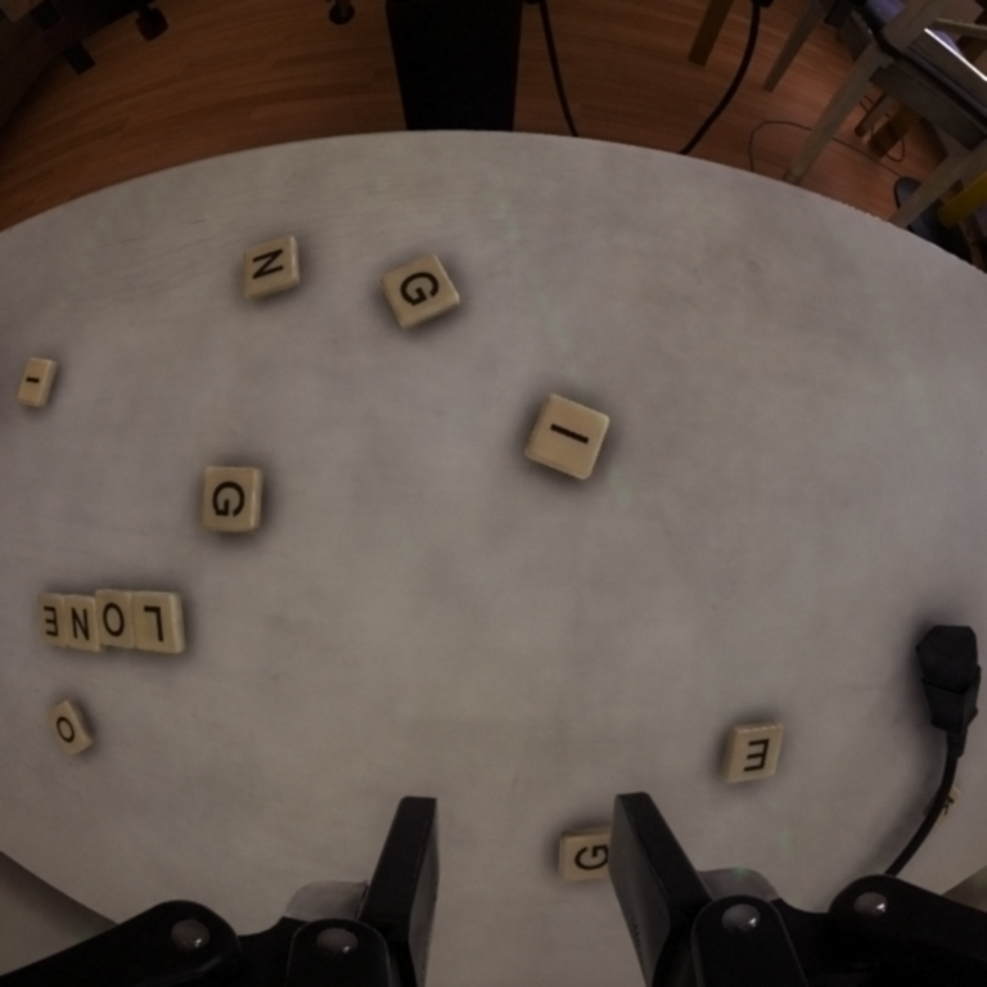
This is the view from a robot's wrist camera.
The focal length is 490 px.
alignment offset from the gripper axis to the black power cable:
0.162 meters right / 0.010 meters up
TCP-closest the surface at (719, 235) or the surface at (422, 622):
the surface at (422, 622)
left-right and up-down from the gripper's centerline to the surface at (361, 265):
0.049 meters left / 0.149 meters up
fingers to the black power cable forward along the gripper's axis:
0.027 meters
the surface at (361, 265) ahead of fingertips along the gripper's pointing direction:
0.050 meters
